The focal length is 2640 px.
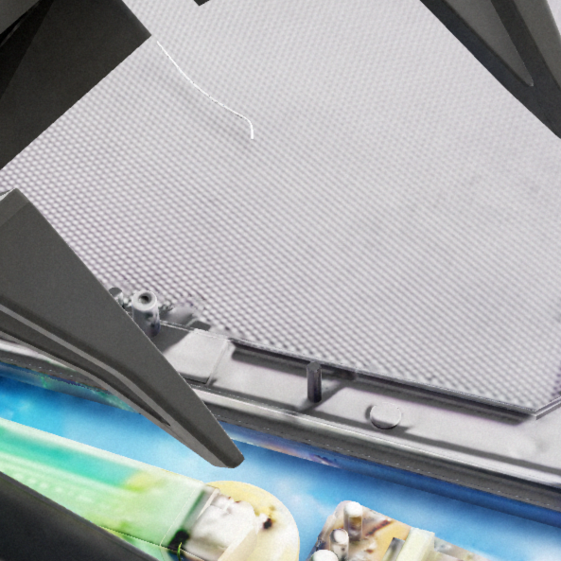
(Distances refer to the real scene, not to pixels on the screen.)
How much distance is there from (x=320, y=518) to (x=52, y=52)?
7.99 inches

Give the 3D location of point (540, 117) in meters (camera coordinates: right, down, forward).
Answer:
(0.055, -0.035, 0.563)

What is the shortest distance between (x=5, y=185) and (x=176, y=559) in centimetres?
14.8

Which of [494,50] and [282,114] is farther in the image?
[282,114]

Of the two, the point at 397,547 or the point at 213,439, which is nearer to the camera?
the point at 213,439

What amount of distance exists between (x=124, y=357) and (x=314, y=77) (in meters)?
0.30

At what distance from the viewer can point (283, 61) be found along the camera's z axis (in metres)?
0.80

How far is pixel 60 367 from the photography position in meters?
0.72

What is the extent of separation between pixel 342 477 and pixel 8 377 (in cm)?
9.8

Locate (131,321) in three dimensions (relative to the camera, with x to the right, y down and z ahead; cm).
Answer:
(-2.8, 0.8, 50.6)

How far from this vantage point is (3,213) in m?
0.49

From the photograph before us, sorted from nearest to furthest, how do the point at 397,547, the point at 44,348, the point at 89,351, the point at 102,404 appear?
1. the point at 89,351
2. the point at 44,348
3. the point at 397,547
4. the point at 102,404

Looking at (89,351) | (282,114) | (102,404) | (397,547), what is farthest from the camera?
(282,114)

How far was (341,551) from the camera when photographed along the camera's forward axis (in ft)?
2.23

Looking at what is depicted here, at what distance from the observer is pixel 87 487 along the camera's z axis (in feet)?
2.25

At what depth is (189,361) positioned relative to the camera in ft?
2.37

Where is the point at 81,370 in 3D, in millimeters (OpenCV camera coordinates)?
(-40, 18, 538)

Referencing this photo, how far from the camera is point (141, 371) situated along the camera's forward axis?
20.07 inches

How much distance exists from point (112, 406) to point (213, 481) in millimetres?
37

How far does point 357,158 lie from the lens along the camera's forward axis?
0.77 m

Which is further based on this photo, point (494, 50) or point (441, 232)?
point (441, 232)

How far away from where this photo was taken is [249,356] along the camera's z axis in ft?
2.38

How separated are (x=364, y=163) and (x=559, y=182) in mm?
57
